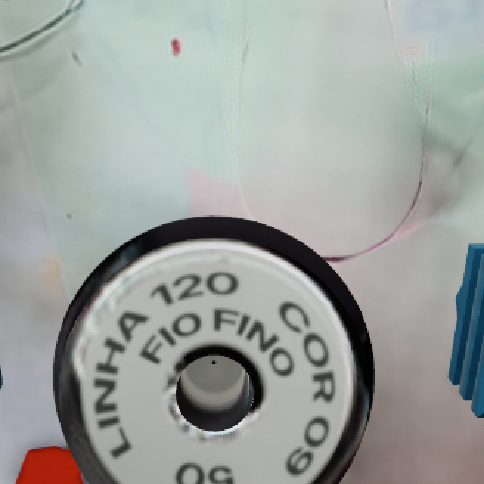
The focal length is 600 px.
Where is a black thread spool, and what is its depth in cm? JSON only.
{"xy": [182, 409], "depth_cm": 6.3}
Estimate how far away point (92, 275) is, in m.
0.068
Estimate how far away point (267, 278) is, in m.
0.061
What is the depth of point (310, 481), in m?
0.062
